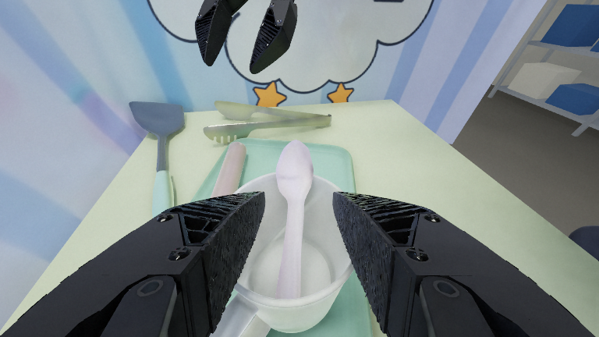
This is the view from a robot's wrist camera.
What's the left-right and up-down distance between where the gripper is pointing and the point at (279, 295)? Use cm. Format: JSON Count right and down as positive. Answer: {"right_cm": -1.7, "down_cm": 9.7}
To line the hand up with the pink spoon seen at (292, 158), how far left or right, and how far up or down? Use cm. Format: JSON Positive means right and down. Answer: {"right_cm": -0.6, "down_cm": -1.8}
How far is the pink rolling pin seen at (234, 169) from my fingertips? Use cm. Format: JSON Answer: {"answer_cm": 18.8}
Relative to the gripper's current aim, how far over and up or down is the point at (152, 119)? Use cm. Format: JSON Positive means right and down. Answer: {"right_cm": -29.8, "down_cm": -5.8}
How far sideways, vertically and forward or back is the point at (261, 264) from the tool tip? Use cm. Format: JSON Positive means right and down and forward. Answer: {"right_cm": -4.0, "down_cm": 9.9, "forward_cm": 6.9}
How much further along its pointing direction must the tool tip go to reach the level of the pink spoon seen at (292, 158)? Use cm. Format: JSON Answer: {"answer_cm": 4.6}
